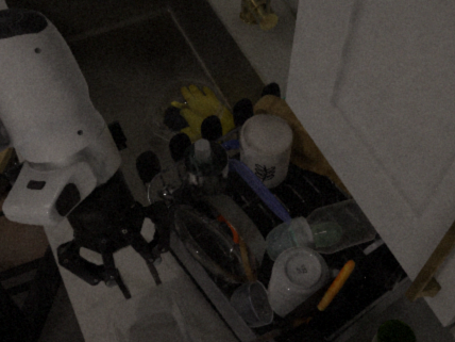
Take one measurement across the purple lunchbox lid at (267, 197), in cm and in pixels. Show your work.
Actual span ≈ 13.0 cm
Endpoints: (232, 158), (290, 222)
Span in the image = √((290 - 232)² + (222 - 158)²) = 86 px
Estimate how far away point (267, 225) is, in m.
0.986
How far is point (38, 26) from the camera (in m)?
0.522
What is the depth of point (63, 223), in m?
0.973
